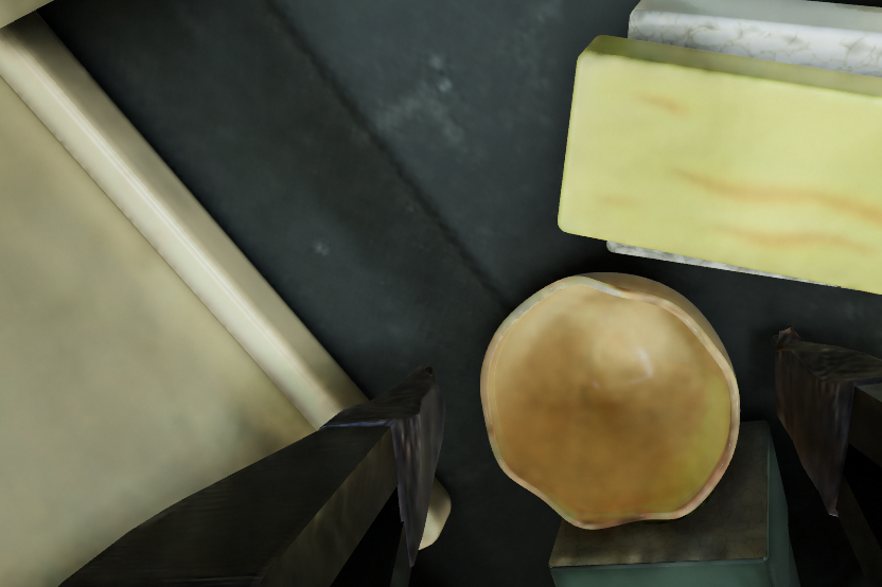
You point straight at point (496, 312) after moving 1.9 centimetres to the left and 0.0 centimetres up.
The displacement from the fingertips to point (453, 361) in the end-effector frame is 2.8 centimetres to the left, 1.3 centimetres down and 1.8 centimetres forward.
Measured from the fingertips, point (260, 66) is 8.2 centimetres away.
Moving straight along its axis, the tool tip reaches the level of point (496, 312) after 1.6 centimetres.
